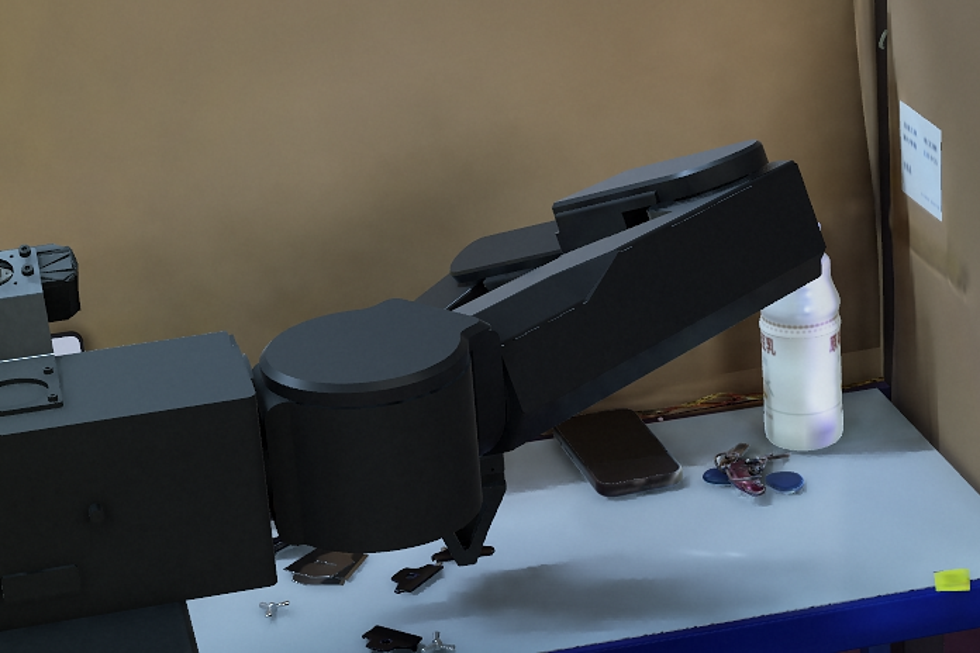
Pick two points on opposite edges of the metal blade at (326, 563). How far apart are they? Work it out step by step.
Actual span ~ 5.0 cm
Endpoints: (291, 563), (353, 563)
Apparent span = 353 - 291 = 62 px
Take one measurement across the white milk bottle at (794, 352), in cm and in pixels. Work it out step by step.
Actual span ~ 6.6 cm
Endpoints: (762, 353), (840, 351)
Apparent span = sqrt((840 - 762)**2 + (353 - 351)**2) = 78 px
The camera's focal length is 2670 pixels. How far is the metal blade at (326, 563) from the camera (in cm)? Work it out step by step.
Depth = focal length * actual span / apparent span = 2670 * 5.0 / 62 = 215.3 cm
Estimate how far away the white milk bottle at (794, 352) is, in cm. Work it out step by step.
Depth = focal length * actual span / apparent span = 2670 * 6.6 / 78 = 225.9 cm
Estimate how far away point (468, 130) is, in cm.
225.6
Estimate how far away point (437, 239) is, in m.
2.281
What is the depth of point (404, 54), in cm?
222.4
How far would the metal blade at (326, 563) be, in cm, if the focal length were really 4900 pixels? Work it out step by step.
Depth = focal length * actual span / apparent span = 4900 * 5.0 / 62 = 395.2 cm
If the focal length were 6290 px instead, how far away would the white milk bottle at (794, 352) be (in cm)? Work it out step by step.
Depth = focal length * actual span / apparent span = 6290 * 6.6 / 78 = 532.2 cm
